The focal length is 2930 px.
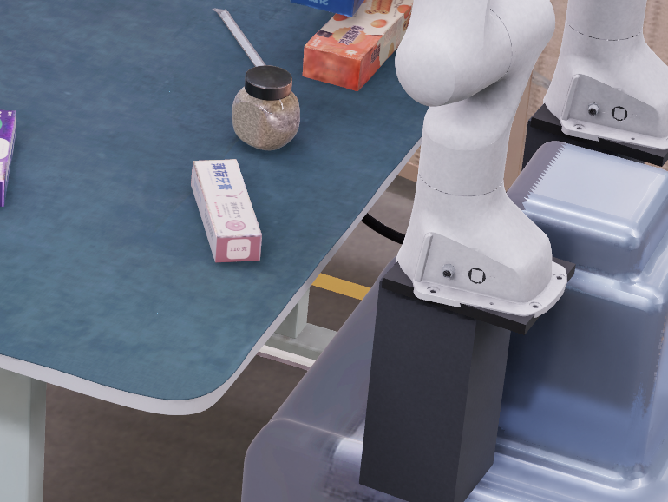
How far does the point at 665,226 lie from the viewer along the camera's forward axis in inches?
159.43

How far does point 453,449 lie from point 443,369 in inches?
4.81

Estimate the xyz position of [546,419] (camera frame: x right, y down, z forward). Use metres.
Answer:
(0.297, 0.235, 4.086)

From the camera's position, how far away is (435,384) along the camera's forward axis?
386.7cm

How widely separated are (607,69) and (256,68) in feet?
1.637

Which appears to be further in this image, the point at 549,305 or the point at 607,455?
the point at 607,455

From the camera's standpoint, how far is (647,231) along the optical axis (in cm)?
395.4

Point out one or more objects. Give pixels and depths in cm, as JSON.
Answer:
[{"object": "white toothpaste box", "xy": [226, 194], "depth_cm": 389.9}]

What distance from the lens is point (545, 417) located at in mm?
4085

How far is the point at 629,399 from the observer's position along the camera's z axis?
4.017m

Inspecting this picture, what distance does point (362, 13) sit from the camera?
170.93 inches

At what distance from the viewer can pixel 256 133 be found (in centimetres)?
406.2

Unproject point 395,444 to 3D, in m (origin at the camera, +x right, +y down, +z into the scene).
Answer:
(0.082, 0.259, 3.945)

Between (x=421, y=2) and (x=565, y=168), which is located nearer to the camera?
(x=421, y=2)

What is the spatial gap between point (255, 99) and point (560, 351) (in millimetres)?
544

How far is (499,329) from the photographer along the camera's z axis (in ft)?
12.783

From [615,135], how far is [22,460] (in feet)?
3.125
